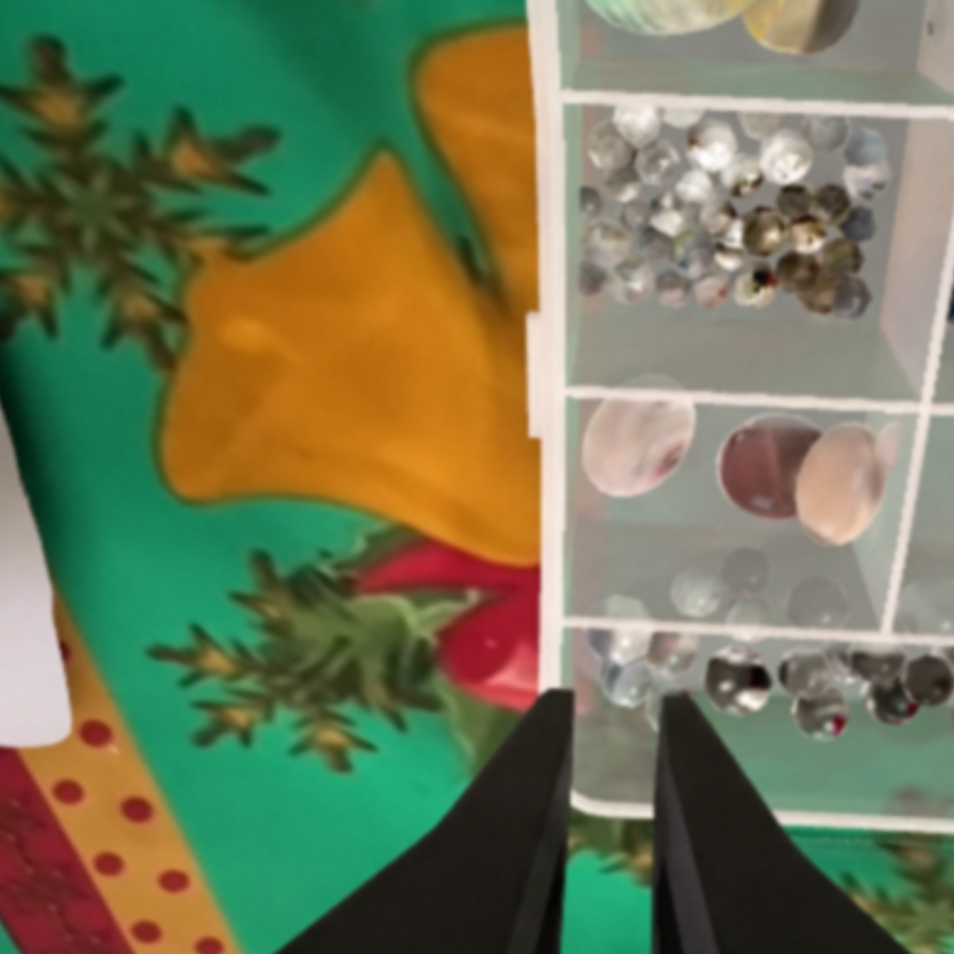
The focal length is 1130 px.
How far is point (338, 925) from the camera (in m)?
0.07
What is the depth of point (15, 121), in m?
0.15
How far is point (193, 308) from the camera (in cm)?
15.9
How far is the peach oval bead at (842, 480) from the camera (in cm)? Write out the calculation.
Actual size ≈ 1.7 cm
Edges: (820, 543), (863, 425)
Size in pixels = √((863 - 820)² + (543 - 425)²) = 126 px
Distance = focal length × actual size / size in pixels = 1130 × 1.7 / 126 = 15.2 cm
